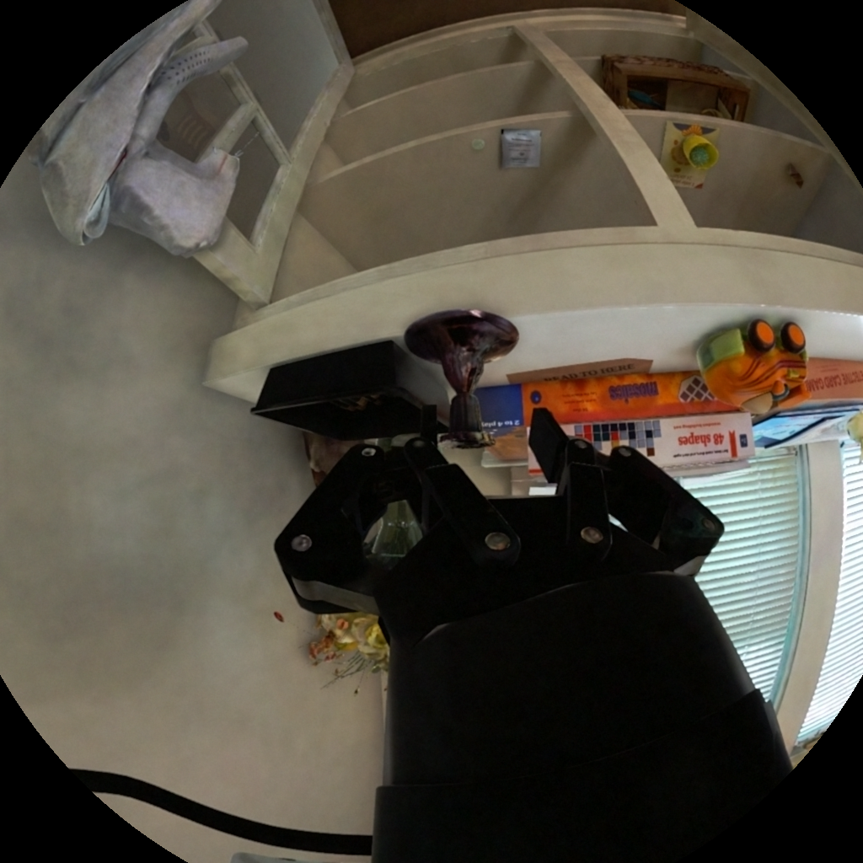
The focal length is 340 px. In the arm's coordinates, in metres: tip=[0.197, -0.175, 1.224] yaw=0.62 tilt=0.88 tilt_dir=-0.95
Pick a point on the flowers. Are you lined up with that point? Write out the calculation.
Flowers: at (361, 634)
Where the gripper would land, going straight down: (442, 13)
Error right in the picture ≈ -0.123 m
Error up in the picture ≈ -0.324 m
Picture right, in the arm's axes = (cos(yaw), sin(yaw)) = (cos(0.62), sin(0.62)) = (0.814, 0.581)
Picture up, in the arm's axes = (-sin(yaw), cos(yaw)) = (-0.581, 0.814)
Move = error right · picture right + error up · picture up = -0.123 · (0.814, 0.581) + (-0.324) · (-0.581, 0.814) = (0.088, -0.335) m
New position = tip + move = (0.197, -0.175) + (0.088, -0.335) = (0.285, -0.510) m
Length of the move = √(0.088² + (-0.335)²) = 0.346 m
Lined up (within 0.02 m)? 0.346 ≥ 0.02, so no
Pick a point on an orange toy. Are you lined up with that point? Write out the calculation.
Orange toy: at (737, 358)
Where the gripper would land, going straight down: (442, 13)
Error right in the picture ≈ 0.224 m
Error up in the picture ≈ -0.005 m
Picture right, in the arm's axes = (cos(yaw), sin(yaw)) = (cos(0.62), sin(0.62)) = (0.814, 0.581)
Picture up, in the arm's axes = (-sin(yaw), cos(yaw)) = (-0.581, 0.814)
Move = error right · picture right + error up · picture up = 0.224 · (0.814, 0.581) + (-0.005) · (-0.581, 0.814) = (0.185, 0.126) m
New position = tip + move = (0.197, -0.175) + (0.185, 0.126) = (0.382, -0.049) m
Length of the move = √(0.185² + 0.126²) = 0.224 m
Lined up (within 0.02 m)? 0.224 ≥ 0.02, so no
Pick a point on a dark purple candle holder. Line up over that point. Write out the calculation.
Dark purple candle holder: at (465, 345)
Where the gripper would land, going straight down: (442, 13)
Error right in the picture ≈ 0.000 m
Error up in the picture ≈ -0.064 m
Picture right, in the arm's axes = (cos(yaw), sin(yaw)) = (cos(0.62), sin(0.62)) = (0.814, 0.581)
Picture up, in the arm's axes = (-sin(yaw), cos(yaw)) = (-0.581, 0.814)
Move = error right · picture right + error up · picture up = 0.000 · (0.814, 0.581) + (-0.064) · (-0.581, 0.814) = (0.037, -0.052) m
New position = tip + move = (0.197, -0.175) + (0.037, -0.052) = (0.234, -0.227) m
Length of the move = √(0.037² + (-0.052)²) = 0.064 m
Lined up before moving (within 0.02 m)? 0.064 ≥ 0.02, so no
